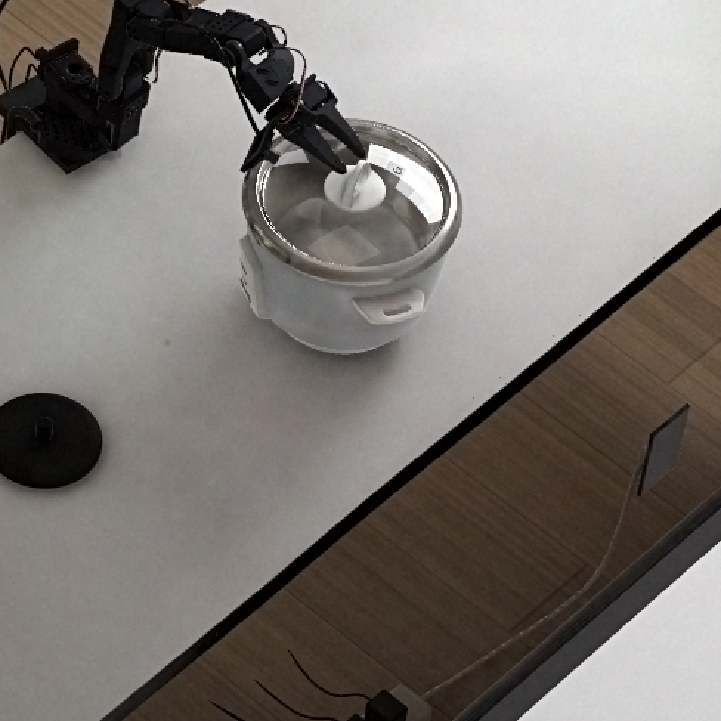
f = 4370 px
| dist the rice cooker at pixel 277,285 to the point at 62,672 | 0.48 metres. |
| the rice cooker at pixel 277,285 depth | 4.54 metres. |
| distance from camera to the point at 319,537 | 4.48 metres. |
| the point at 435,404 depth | 4.61 metres. |
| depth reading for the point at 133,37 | 4.58 metres. |
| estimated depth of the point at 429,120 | 4.87 metres. |
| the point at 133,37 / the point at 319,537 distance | 0.56 metres. |
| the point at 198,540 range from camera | 4.46 metres. |
